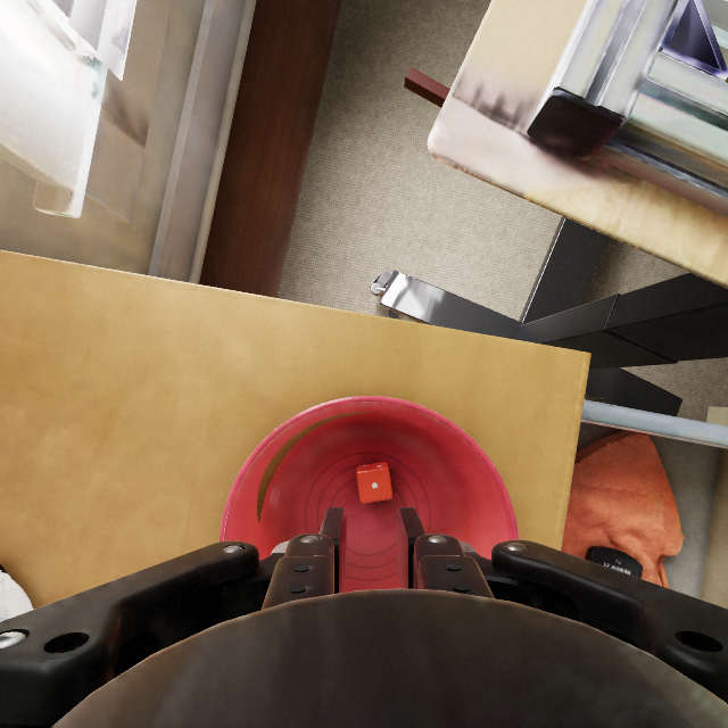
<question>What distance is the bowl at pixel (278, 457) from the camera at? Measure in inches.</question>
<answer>8.5</answer>
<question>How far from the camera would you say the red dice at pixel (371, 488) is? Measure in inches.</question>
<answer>8.4</answer>
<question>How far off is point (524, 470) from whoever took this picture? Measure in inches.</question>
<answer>9.3</answer>
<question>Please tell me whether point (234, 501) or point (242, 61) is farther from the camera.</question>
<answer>point (242, 61)</answer>
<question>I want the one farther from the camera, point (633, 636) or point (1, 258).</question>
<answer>point (1, 258)</answer>
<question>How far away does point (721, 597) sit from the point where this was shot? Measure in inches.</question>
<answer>17.0</answer>
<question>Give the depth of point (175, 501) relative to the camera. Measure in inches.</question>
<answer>9.2</answer>
